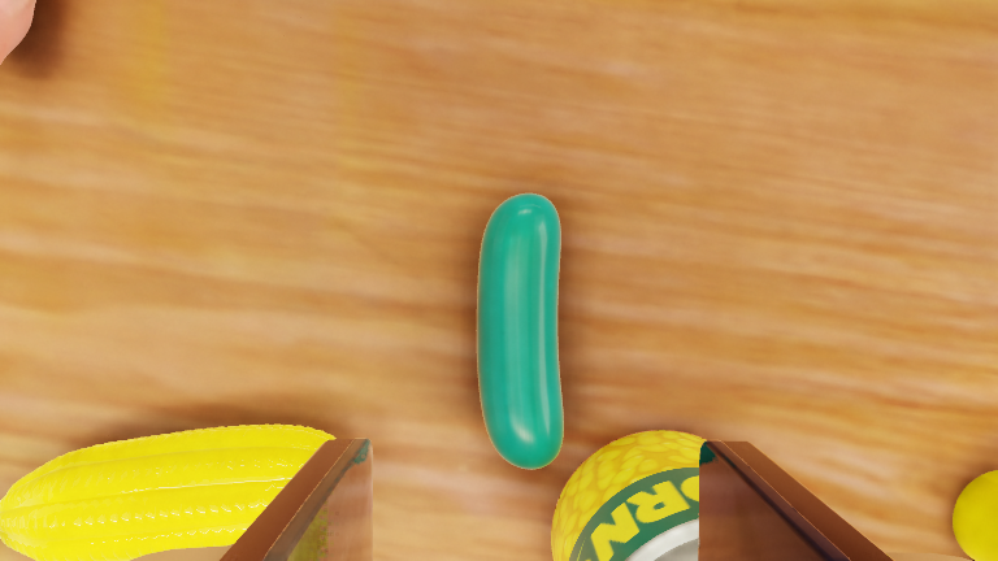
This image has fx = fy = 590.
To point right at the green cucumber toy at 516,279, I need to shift 1 mm to the left and 30 mm up.
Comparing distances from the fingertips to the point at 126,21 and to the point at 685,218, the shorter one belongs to the point at 685,218.
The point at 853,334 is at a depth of 172 mm.
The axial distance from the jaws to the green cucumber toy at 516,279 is 61 mm.
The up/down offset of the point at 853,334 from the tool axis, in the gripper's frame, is 13 mm up.
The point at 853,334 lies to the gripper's right.
